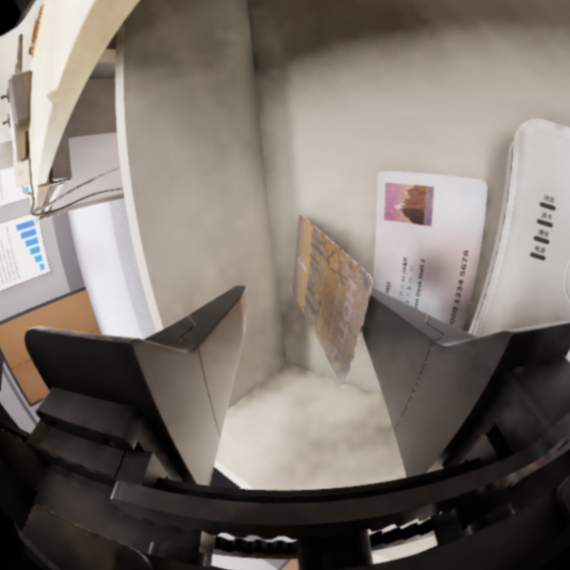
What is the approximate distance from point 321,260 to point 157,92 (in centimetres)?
11.7

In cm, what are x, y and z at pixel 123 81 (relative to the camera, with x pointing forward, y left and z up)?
(8.5, 7.3, 9.1)

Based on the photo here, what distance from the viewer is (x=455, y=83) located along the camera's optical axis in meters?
0.083

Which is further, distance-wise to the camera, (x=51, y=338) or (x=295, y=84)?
(x=295, y=84)

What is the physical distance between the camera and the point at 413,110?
10.1 cm

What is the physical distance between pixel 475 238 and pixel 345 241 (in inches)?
2.77

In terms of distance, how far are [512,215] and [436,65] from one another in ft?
0.253

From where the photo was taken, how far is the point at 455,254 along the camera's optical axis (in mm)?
112

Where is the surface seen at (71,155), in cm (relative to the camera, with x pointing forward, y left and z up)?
(81.2, 88.4, 52.7)

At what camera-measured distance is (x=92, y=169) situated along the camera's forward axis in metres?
1.034

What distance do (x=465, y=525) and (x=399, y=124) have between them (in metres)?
0.144

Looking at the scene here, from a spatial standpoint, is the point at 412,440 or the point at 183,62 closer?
the point at 412,440

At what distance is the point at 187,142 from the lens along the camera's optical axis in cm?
12.1

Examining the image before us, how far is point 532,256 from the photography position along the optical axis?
71mm

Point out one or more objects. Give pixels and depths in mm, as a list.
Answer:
- hotel card (318,266): 136 mm

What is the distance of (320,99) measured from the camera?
0.126 m

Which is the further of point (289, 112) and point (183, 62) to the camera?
point (289, 112)

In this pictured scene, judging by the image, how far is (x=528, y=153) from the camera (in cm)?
6.0
